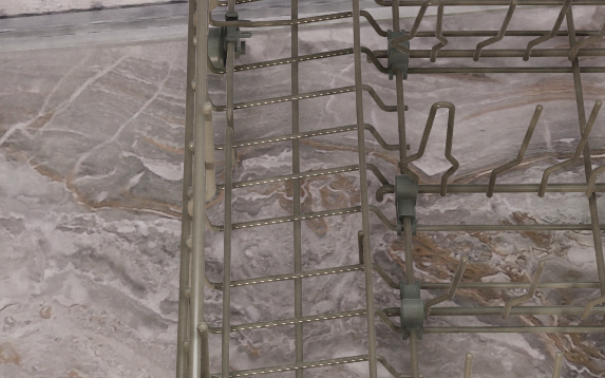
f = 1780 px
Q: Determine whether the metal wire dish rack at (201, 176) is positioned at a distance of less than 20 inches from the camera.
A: no
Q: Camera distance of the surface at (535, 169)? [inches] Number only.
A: 42
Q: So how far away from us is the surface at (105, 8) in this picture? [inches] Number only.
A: 46
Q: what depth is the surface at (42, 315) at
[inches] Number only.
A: 40
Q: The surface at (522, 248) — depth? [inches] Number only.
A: 41
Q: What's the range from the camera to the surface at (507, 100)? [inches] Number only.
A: 44
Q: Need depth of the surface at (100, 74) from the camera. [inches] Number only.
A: 44
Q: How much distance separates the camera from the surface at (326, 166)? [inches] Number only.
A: 42
